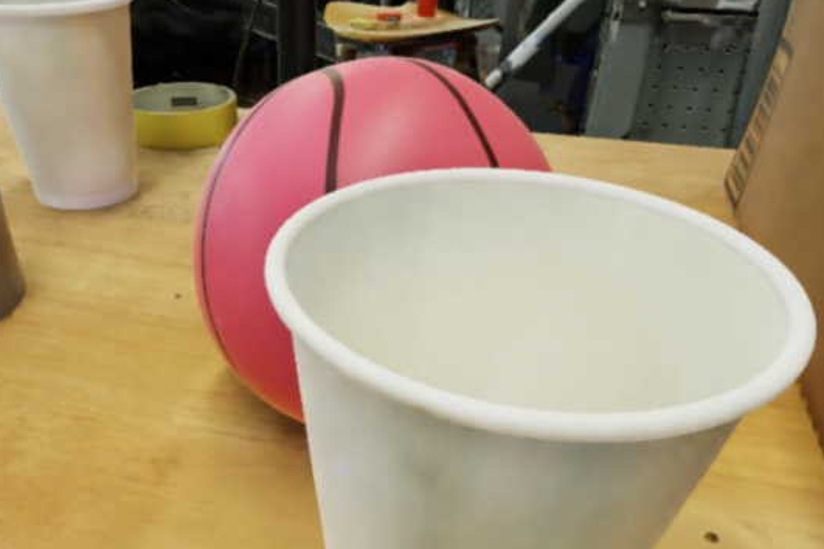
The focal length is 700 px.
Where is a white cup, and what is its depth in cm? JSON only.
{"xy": [602, 357], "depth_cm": 16.0}
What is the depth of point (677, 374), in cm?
14.2
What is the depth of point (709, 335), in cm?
13.3
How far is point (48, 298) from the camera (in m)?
0.33
